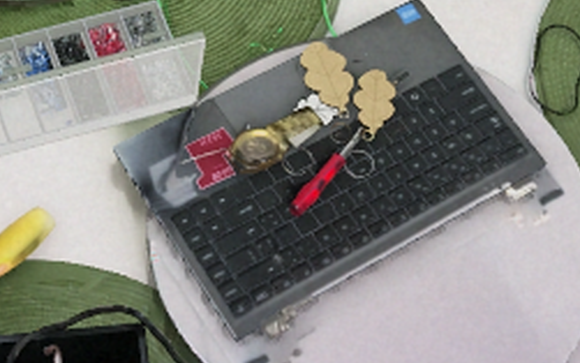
Q: What is the Euclidean distance between point x=537, y=347 and the clear compartment box seen at x=100, y=107? Use centimeters. Return JSON.
A: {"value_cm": 44}
Q: Find the depth of the clear compartment box seen at x=100, y=107. Use centimeters. Return JSON.
A: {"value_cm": 169}
Q: Can you tell how far point x=202, y=116 is from the camera? Use centimeters. Return JSON.
A: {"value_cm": 171}
Q: Estimate, in the real 3D scene, the distance from point x=324, y=220 to point x=33, y=232. Use centimeters. Return JSON.
A: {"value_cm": 26}
Q: Give me the range from the camera to point x=470, y=163. Use centimeters. Return JSON.
A: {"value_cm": 172}
Q: Guess how far point x=537, y=347 is from the lens. Use centimeters. Return JSON.
A: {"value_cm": 166}
Q: Does point x=467, y=75 sit beyond the 100 cm mark from the camera? Return JSON.
A: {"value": true}
